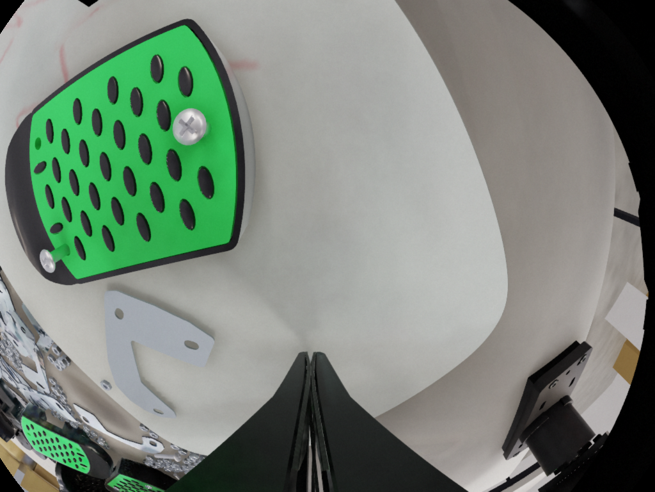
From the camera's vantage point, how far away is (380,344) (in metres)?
0.11

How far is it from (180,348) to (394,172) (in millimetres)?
112

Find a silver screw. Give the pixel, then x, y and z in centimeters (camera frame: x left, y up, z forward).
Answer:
[50, 261], at (8.5, -0.5, 5.1)

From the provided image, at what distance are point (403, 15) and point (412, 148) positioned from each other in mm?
50

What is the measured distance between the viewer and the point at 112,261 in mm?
65

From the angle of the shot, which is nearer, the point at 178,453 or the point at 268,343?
the point at 268,343

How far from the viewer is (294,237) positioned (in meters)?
0.09

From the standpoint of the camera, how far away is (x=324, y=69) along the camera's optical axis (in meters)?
0.07

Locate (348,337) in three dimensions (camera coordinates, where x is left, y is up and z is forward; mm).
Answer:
(-9, -39, 110)

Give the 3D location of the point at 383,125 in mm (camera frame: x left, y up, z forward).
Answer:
(-18, 39, 81)

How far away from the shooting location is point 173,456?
0.448 feet

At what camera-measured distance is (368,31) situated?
68mm

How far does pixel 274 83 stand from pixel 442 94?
0.06 m

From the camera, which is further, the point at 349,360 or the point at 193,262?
the point at 349,360

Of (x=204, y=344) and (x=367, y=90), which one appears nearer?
(x=367, y=90)

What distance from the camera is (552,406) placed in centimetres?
16.0

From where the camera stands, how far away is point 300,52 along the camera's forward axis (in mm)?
69

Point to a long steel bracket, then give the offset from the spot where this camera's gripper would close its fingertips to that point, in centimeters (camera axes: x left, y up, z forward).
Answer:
(91, 421), offset (18.6, -9.8, 3.1)

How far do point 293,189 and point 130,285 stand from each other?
79 millimetres
